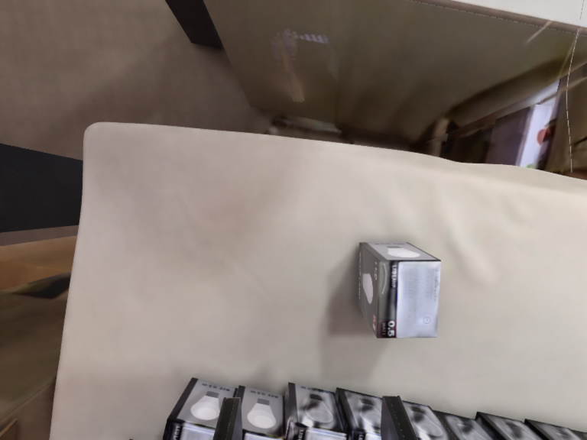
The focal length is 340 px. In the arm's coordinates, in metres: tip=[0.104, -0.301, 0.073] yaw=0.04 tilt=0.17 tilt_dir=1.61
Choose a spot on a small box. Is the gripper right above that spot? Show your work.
Small box: at (411, 299)
Going straight down, the gripper lands at: (302, 315)
Offset right in the image ≈ 0.064 m
Offset up in the image ≈ 0.029 m
Image right, in the arm's axes = (cos(yaw), sin(yaw)) = (cos(0.04), sin(0.04)) = (0.999, 0.040)
Image up, in the arm's axes = (-sin(yaw), cos(yaw)) = (-0.040, 0.999)
Move = offset right × image right + offset up × image up = 0.064 × (0.999, 0.040) + 0.029 × (-0.040, 0.999) = (0.063, 0.032) m
Target = tip + move = (0.104, -0.301) + (0.063, 0.032) = (0.167, -0.269) m
Length of the move = √(0.063² + 0.032²) = 0.071 m
Lined up (within 0.02 m)? 0.071 ≥ 0.02, so no
